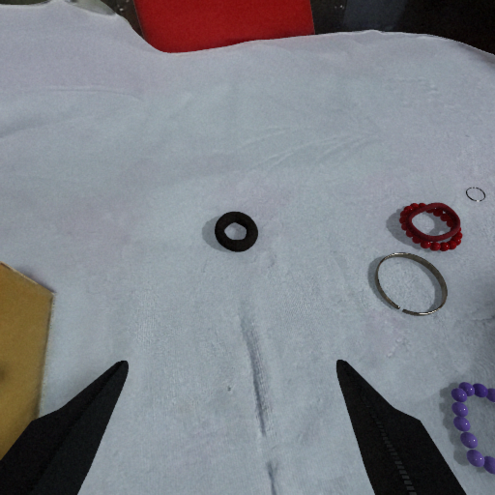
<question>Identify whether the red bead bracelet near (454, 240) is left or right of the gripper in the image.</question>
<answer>right</answer>
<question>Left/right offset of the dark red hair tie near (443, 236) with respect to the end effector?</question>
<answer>right by 20.2 centimeters</answer>
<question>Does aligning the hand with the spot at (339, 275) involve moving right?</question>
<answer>yes</answer>
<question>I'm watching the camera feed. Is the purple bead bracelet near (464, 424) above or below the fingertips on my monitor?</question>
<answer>below</answer>
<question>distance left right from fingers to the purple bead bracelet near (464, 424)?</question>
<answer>right by 16.0 centimeters</answer>
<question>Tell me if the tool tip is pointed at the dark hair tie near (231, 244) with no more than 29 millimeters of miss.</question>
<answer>yes</answer>
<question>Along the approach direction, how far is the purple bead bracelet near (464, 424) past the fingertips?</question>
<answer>4.6 centimeters</answer>
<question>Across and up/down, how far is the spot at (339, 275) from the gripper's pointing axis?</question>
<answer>right by 9.7 centimeters / down by 3.3 centimeters</answer>
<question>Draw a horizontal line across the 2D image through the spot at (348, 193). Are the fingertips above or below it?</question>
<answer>below</answer>
